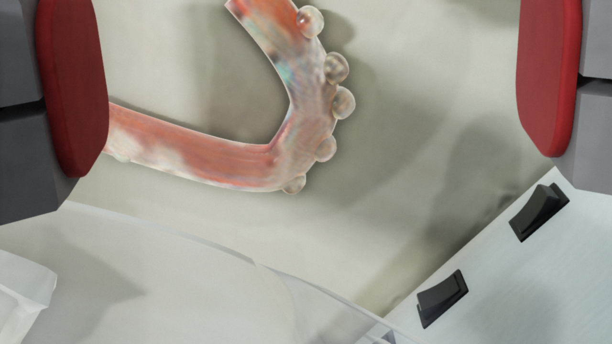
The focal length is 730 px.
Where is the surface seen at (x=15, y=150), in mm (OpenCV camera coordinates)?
(-44, -3, 110)

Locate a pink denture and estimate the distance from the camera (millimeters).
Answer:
(253,165), 181 millimeters

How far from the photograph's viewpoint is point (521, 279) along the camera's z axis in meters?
0.167

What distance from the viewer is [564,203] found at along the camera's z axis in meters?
0.173

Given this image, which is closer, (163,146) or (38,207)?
(38,207)

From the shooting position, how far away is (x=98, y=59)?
138mm

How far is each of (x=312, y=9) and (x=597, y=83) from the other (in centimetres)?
7.4

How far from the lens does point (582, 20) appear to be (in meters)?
0.109

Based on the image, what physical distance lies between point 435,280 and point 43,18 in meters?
0.125

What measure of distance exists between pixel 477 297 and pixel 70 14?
0.370 feet

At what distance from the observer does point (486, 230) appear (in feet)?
0.634

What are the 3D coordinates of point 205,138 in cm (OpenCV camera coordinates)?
(-2.5, -0.8, 18.3)

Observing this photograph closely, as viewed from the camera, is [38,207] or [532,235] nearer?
[38,207]

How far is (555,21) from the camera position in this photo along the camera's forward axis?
0.114 meters

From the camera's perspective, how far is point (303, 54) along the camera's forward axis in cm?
17.0

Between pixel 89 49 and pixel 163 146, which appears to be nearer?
pixel 89 49

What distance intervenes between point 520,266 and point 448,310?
0.073ft

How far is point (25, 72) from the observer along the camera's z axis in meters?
0.108
